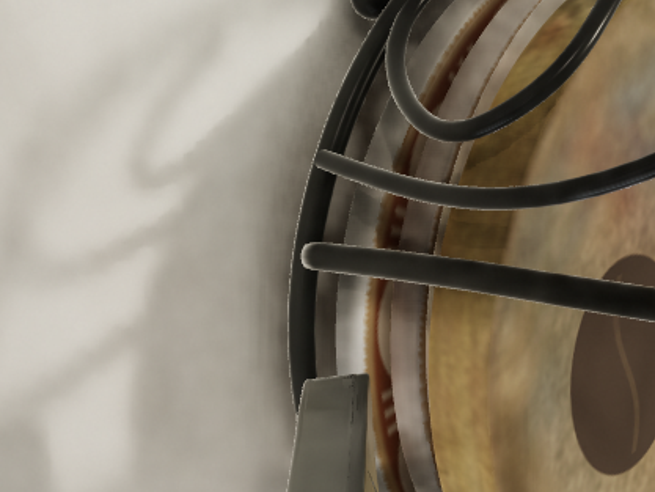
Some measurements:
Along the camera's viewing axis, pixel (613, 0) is 15.9 cm out.
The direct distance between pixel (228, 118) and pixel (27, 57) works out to 3.1 cm.
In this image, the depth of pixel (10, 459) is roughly 16.4 cm.
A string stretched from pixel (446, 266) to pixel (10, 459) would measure 5.5 cm.
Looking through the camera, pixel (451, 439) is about 17.0 cm away.
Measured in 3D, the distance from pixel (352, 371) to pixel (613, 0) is 5.8 cm.
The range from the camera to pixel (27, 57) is 15.7 cm.
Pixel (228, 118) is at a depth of 18.0 cm.
